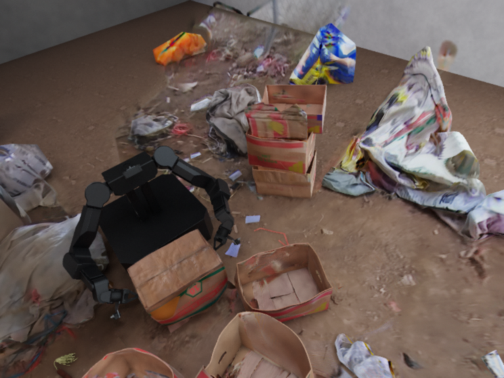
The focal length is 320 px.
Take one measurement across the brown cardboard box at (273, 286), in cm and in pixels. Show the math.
Physical span ≈ 46.3 cm
Opposite edges: (239, 296), (324, 272)
Apparent span = √((324 − 239)² + (296 − 272)²) = 88 px
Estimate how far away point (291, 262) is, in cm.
187.8
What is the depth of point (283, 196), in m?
2.419
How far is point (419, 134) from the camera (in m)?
2.281
